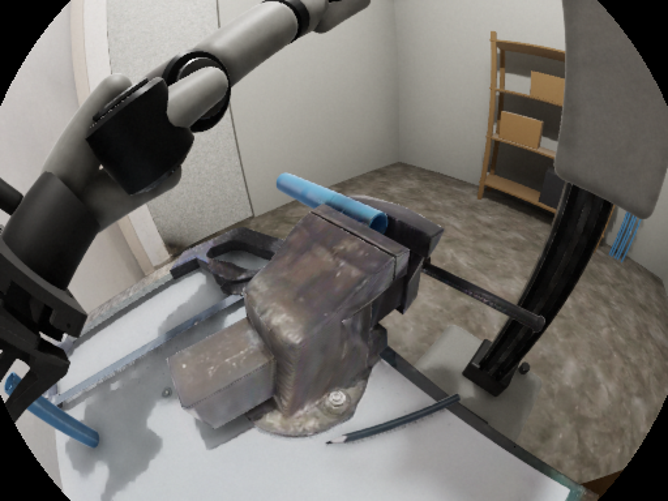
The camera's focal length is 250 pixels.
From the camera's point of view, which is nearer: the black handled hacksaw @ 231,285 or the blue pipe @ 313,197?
blue pipe
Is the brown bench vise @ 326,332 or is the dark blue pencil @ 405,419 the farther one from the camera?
dark blue pencil
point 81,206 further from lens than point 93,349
No
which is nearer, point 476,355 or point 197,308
point 197,308
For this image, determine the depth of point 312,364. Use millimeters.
137
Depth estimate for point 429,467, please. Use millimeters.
122
